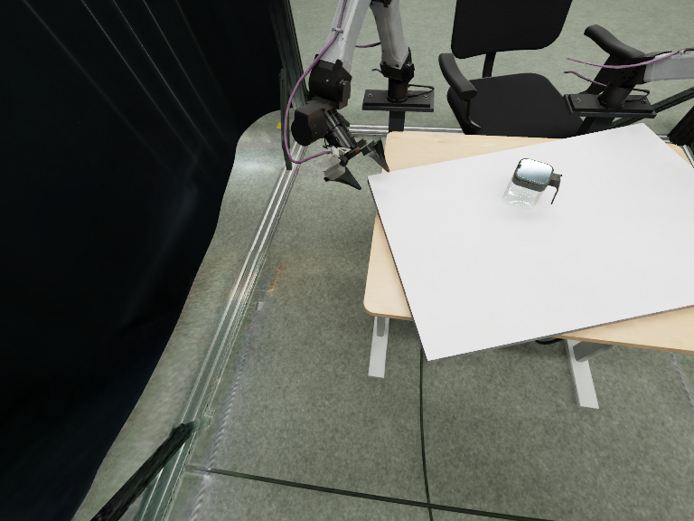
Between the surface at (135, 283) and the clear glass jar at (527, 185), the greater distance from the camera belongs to the surface at (135, 283).
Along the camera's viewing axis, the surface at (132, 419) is 1.22 m out.
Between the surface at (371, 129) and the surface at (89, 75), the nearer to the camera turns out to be the surface at (89, 75).
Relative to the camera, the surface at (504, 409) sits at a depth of 1.15 m.
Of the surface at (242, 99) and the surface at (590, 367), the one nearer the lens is the surface at (590, 367).
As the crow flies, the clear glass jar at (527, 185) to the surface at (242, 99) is 1.87 m.
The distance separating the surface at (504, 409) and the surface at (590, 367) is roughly 0.37 m.
